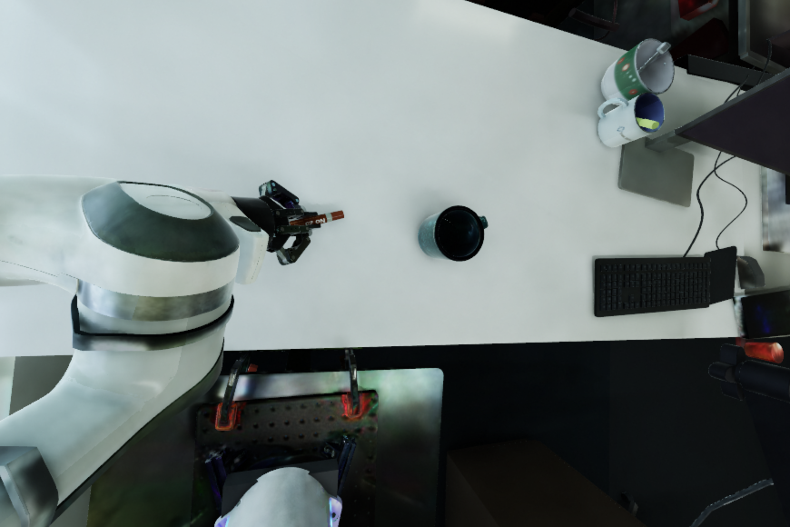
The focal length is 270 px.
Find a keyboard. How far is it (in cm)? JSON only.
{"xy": [674, 279], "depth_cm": 77.2}
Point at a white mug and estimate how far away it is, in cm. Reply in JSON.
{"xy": [612, 129], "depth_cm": 69.3}
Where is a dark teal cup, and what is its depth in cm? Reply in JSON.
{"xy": [459, 235], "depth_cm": 59.5}
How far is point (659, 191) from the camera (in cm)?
77.8
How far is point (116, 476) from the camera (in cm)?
42.1
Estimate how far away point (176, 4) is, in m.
0.482
